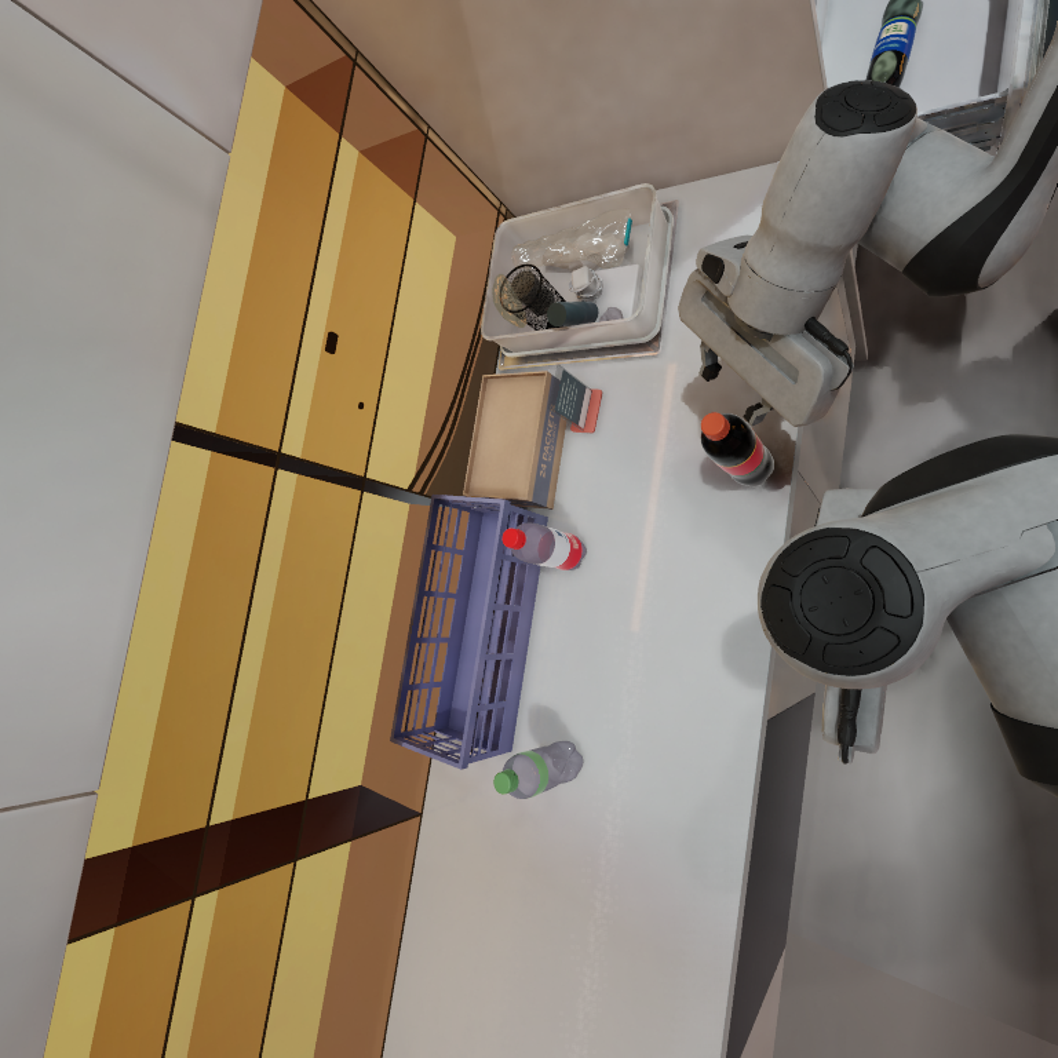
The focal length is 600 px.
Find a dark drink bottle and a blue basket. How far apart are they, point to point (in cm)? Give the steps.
Dark drink bottle: pixel (748, 464), depth ≈ 79.4 cm
Blue basket: pixel (486, 573), depth ≈ 114.1 cm
Gap in the image plane ≈ 40.8 cm
Depth gap = 114.1 − 79.4 = 34.7 cm
Total distance = √(gap in the image plane² + depth gap²) = √(40.8² + 34.7²) = 53.6 cm
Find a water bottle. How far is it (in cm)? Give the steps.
Position in the image: (554, 759)
Edge pixels: (537, 748), (550, 789)
Size in the image = √((550 − 537)² + (789 − 748)²) = 43 px
Physical size ≈ 6.1 cm
Depth = focal length × physical size / size in the image = 600 × 6.1 / 43 = 85.1 cm
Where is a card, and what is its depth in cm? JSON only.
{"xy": [584, 407], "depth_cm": 105.9}
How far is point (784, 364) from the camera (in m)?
0.578
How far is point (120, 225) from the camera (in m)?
0.352
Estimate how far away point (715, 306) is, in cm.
62.7
